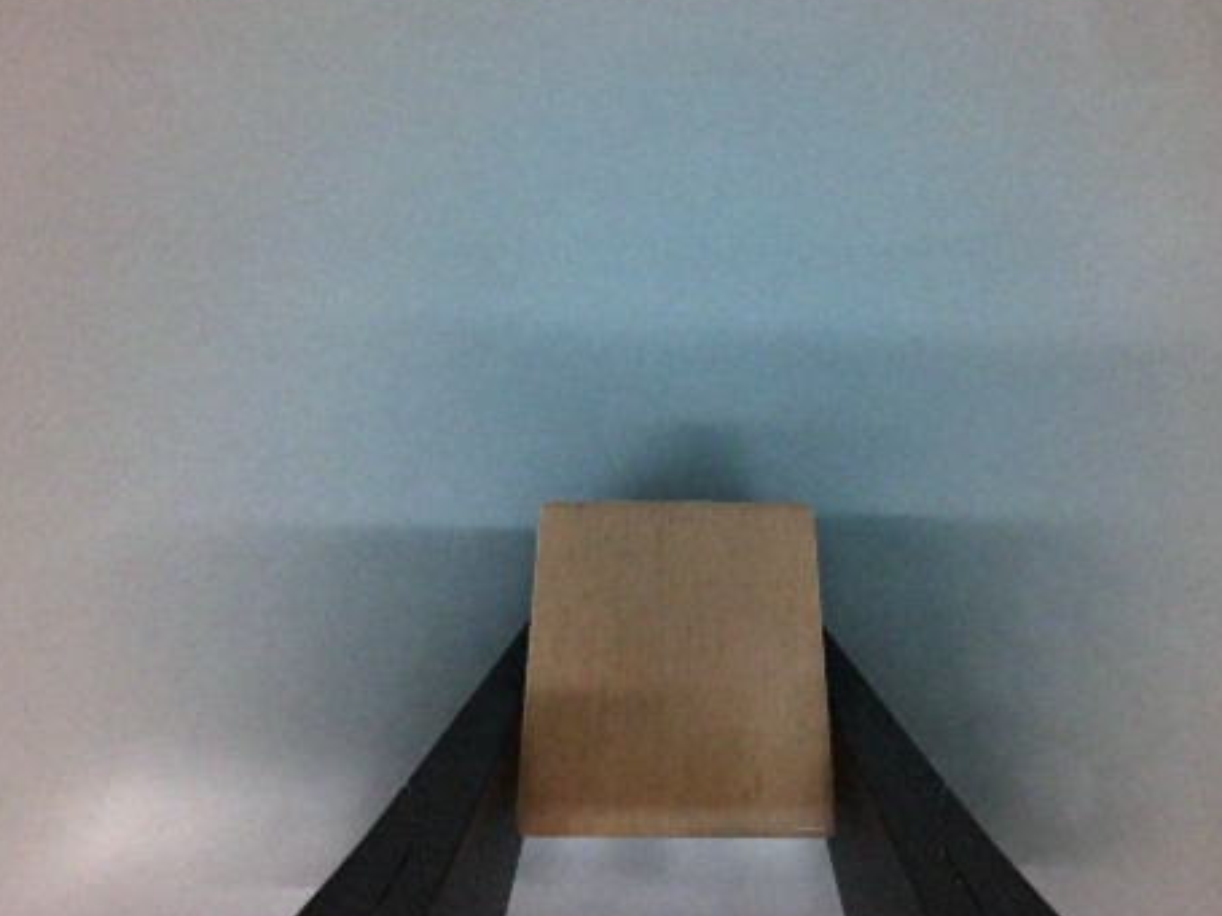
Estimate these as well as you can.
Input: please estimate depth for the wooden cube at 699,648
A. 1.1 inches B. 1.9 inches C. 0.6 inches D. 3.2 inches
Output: D. 3.2 inches
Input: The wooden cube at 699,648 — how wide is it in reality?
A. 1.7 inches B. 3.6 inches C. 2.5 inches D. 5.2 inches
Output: A. 1.7 inches
